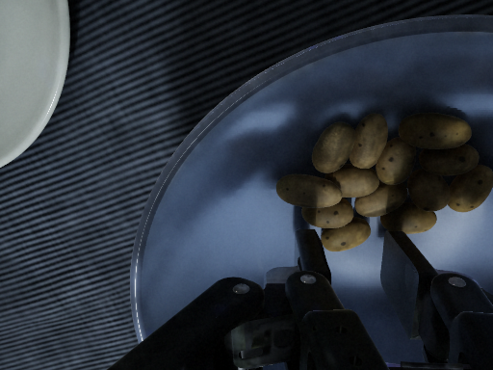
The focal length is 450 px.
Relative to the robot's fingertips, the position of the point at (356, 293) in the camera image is lower.
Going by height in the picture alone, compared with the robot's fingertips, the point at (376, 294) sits lower.
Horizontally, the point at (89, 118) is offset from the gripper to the left.
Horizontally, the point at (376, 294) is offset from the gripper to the right.
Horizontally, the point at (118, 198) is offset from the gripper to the left.
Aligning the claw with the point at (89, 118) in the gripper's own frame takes 0.10 metres left and 0.04 metres up.
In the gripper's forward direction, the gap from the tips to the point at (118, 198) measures 0.03 metres.
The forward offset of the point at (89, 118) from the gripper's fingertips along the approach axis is 0.03 metres.
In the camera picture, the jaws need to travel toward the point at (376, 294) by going down.
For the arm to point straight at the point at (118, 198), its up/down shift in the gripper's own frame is 0.01 metres up.
